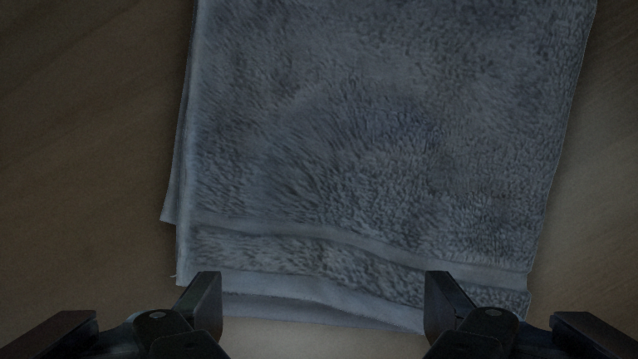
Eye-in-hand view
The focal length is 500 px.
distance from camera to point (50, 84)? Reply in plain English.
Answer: Point (50, 84) sits 24.1 cm from the camera.
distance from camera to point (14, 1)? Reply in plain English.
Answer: Point (14, 1) sits 23.6 cm from the camera.
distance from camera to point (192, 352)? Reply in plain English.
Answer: Point (192, 352) sits 9.4 cm from the camera.
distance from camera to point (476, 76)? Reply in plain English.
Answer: Point (476, 76) sits 22.2 cm from the camera.
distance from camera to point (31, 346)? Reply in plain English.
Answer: Point (31, 346) sits 10.3 cm from the camera.
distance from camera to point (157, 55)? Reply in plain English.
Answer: Point (157, 55) sits 23.9 cm from the camera.
